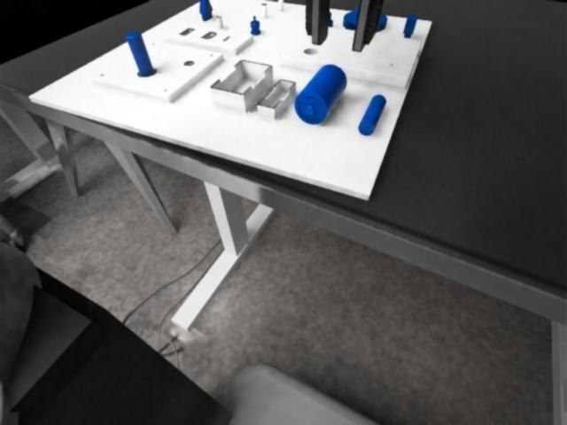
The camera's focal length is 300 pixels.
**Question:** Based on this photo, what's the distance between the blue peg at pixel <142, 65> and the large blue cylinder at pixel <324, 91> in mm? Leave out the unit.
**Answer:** 210

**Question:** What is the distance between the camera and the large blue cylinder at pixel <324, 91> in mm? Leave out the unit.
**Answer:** 274

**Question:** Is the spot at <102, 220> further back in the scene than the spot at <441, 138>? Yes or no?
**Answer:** yes

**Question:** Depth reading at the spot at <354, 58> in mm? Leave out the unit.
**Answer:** 351

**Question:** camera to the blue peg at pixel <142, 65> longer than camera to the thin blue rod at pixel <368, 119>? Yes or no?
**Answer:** yes

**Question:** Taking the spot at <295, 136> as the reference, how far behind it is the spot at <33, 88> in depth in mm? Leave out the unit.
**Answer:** 81

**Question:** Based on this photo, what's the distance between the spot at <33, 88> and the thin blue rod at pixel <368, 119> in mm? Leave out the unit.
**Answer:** 391

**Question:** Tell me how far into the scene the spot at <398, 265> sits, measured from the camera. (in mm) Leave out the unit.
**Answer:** 1068

